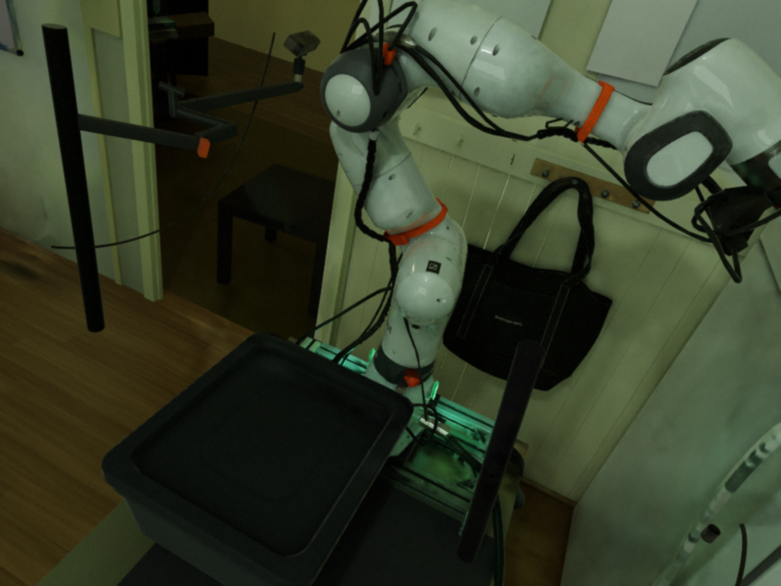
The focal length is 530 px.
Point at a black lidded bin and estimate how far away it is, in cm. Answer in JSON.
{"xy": [266, 439], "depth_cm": 84.1}
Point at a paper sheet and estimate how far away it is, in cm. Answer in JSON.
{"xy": [636, 46], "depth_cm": 121.5}
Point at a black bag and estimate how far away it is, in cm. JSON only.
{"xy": [504, 285], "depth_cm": 159.3}
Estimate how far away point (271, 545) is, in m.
0.707
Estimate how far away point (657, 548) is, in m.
1.084
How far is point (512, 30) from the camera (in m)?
0.636
